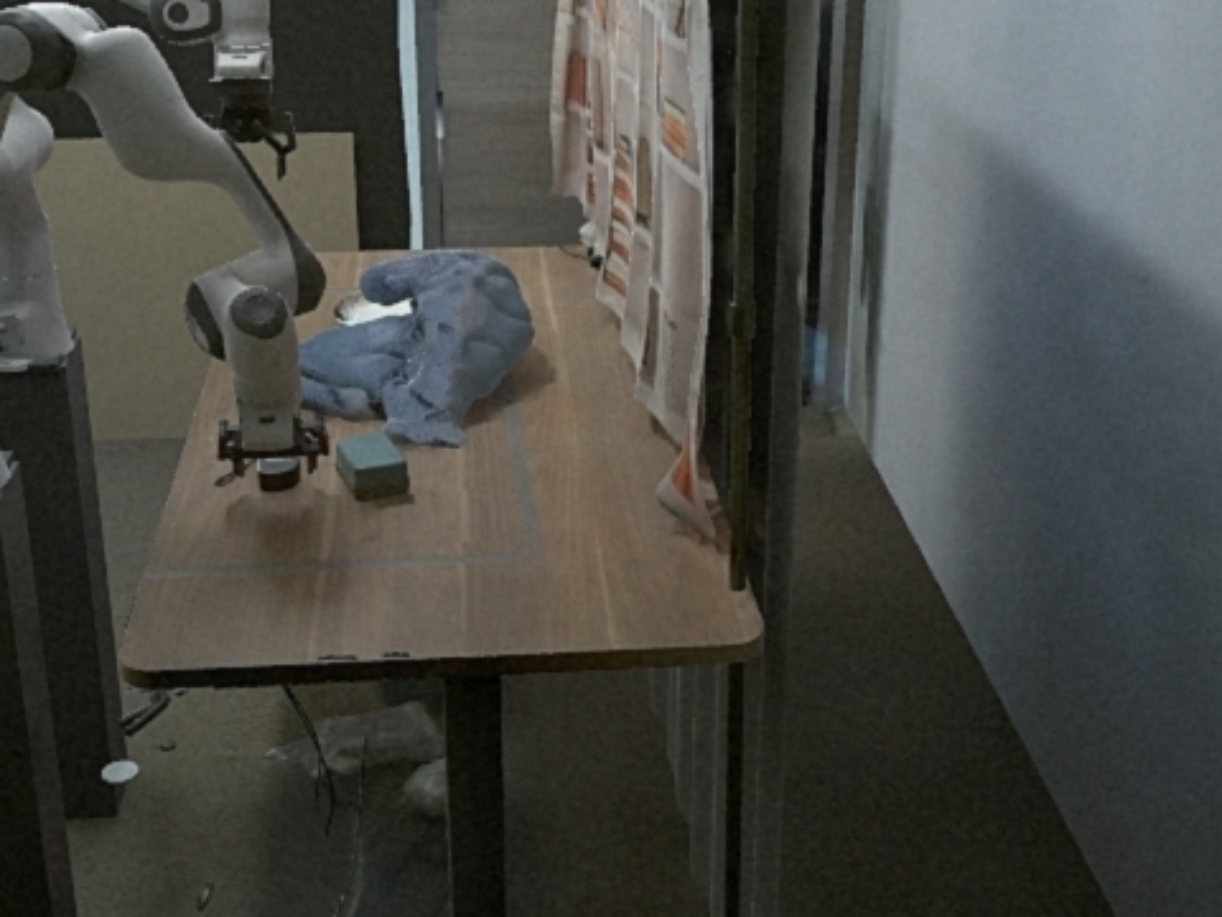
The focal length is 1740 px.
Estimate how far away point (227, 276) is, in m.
2.18
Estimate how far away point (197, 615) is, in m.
2.06
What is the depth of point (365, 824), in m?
3.09
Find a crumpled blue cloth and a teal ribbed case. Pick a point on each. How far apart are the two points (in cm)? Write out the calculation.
Crumpled blue cloth: at (446, 329), depth: about 260.6 cm
Teal ribbed case: at (362, 457), depth: about 234.7 cm
Difference across the image: about 19.7 cm
Depth difference = 260.6 - 234.7 = 25.9 cm
Straight-line distance = sqrt(difference across the image^2 + depth difference^2) = sqrt(19.7^2 + 25.9^2) = 32.5 cm
